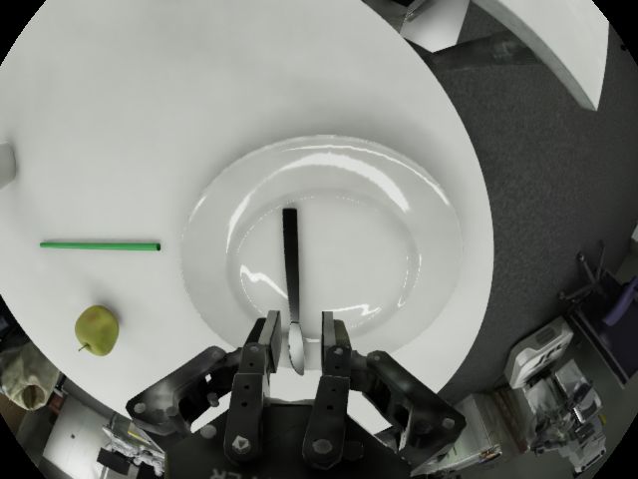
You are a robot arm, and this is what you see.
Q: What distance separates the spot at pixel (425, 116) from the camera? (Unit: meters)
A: Approximately 0.168 metres.
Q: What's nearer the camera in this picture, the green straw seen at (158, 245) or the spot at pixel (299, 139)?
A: Closer: the spot at pixel (299, 139)
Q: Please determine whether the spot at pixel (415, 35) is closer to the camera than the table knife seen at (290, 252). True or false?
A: false
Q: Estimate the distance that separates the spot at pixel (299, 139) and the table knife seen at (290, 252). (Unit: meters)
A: Around 0.092 metres, point to point.
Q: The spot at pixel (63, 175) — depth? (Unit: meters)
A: 0.168 metres from the camera.
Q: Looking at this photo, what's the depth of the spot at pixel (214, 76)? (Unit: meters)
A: Close to 0.148 metres.
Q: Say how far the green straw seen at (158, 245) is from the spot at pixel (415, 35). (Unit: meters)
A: approx 0.660 metres
